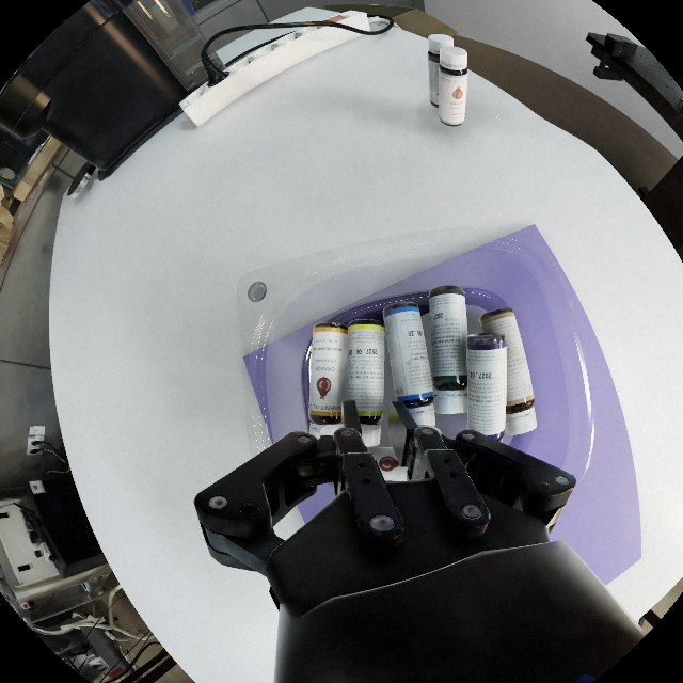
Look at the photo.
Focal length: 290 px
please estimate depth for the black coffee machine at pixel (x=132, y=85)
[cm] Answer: Approximately 25.2 cm
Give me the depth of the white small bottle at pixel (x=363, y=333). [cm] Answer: Approximately 17.6 cm
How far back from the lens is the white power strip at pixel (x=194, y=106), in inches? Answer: Approximately 10.9 in
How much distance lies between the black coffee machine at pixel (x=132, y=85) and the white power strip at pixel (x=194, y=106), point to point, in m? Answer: Approximately 0.158 m
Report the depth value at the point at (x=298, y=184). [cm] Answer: Approximately 24.3 cm
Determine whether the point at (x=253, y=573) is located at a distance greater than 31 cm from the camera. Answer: No
